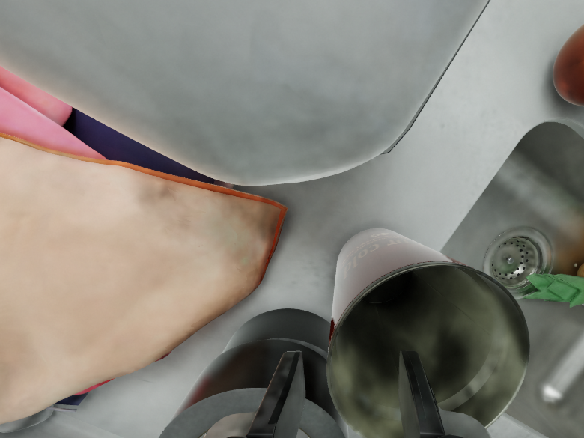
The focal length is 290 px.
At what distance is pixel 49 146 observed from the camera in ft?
0.755

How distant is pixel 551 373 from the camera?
0.365 meters

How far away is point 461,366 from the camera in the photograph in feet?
0.438

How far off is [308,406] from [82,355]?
14.0cm

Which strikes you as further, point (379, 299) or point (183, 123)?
point (379, 299)

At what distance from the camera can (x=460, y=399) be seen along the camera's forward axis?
4.83 inches

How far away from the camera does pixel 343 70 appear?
0.050m

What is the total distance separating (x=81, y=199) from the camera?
210 mm

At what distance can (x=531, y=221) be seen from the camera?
1.146 ft

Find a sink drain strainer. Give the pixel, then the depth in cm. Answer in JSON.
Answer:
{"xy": [509, 261], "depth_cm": 37.7}

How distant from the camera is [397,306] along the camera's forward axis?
8.72 inches

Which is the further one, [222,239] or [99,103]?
[222,239]

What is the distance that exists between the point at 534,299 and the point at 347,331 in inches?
15.66

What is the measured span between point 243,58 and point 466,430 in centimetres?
9.4

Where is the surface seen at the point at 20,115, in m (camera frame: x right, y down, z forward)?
(-0.150, -0.059, 0.230)

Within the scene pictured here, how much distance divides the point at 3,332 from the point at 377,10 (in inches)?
9.79

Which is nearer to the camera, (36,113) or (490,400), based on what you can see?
(490,400)

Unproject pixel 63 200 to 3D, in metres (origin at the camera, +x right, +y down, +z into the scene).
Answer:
(-0.119, -0.008, 0.209)
